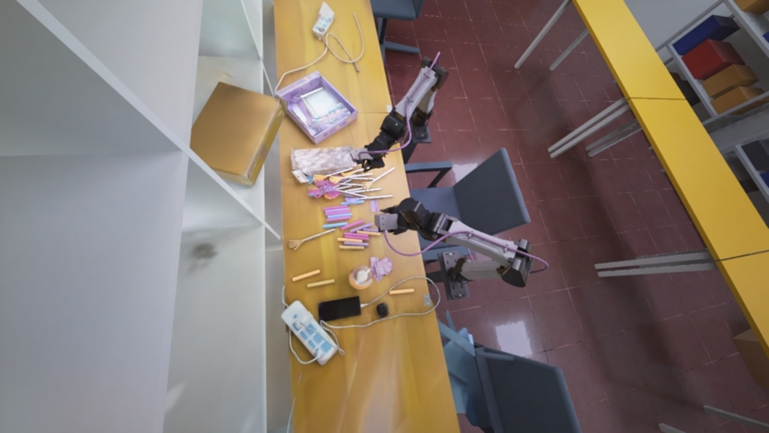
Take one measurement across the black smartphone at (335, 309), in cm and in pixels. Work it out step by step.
True span ≈ 16.5 cm
Opposite edges: (318, 312), (360, 305)
Span in pixels = √((360 − 318)² + (312 − 305)²) = 43 px
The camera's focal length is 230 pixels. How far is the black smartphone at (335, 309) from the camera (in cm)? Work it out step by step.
Distance from the camera = focal length × true span ÷ span in pixels = 230 × 16.5 ÷ 43 = 88.3 cm
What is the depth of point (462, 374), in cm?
121.8
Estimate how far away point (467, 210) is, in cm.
143.0
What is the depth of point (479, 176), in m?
1.320
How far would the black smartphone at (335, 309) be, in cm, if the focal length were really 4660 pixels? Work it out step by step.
Distance from the camera = focal length × true span ÷ span in pixels = 4660 × 16.5 ÷ 43 = 1788.1 cm
